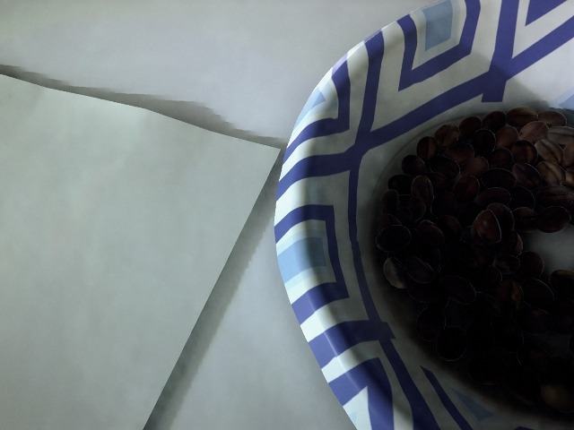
Question: Depth estimate for the coffee bean @ (564, 315), please. [centimeters] Roughly is fine.
Answer: 10

Question: Is the spot at (513, 92) more than 11 cm from where the picture was taken?
Answer: Yes

Question: what's the real distance the spot at (90, 162) to the coffee bean @ (564, 315)
[centimeters] Roughly is fine.
Answer: 17

